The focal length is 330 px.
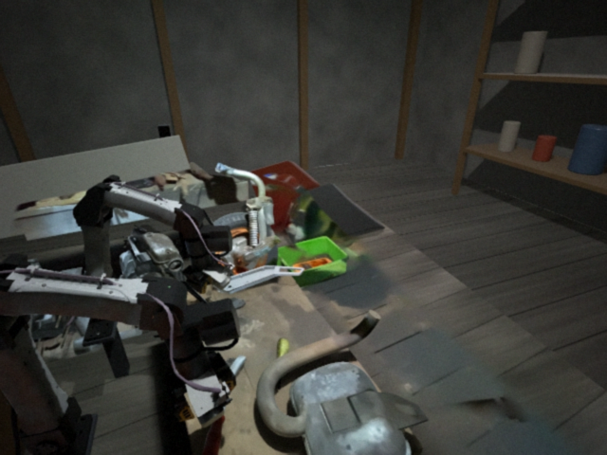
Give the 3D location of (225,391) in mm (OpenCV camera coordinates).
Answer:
(-132, 277, 566)

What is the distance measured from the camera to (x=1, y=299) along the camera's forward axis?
1.496 feet

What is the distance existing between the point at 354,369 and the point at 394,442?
0.555 feet

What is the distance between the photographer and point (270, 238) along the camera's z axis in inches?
58.70

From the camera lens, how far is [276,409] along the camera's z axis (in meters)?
0.709

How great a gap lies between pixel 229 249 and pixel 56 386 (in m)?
0.468

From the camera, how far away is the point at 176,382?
0.604 m

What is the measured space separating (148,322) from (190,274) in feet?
1.476

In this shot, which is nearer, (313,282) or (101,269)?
(101,269)

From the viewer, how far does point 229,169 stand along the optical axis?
58.29 inches

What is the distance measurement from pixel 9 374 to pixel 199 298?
0.988 ft

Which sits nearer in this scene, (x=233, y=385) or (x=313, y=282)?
(x=233, y=385)

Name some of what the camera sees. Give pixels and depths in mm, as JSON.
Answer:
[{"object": "grey exhaust muffler", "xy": [350, 412], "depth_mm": 665}, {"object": "white bracket", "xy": [243, 280], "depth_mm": 1194}]

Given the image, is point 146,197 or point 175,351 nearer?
point 175,351

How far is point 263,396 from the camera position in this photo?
2.399 ft

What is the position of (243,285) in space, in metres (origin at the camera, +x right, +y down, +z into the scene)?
(-0.209, 0.203, 1.161)

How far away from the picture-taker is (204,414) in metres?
0.549

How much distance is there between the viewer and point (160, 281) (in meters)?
0.558
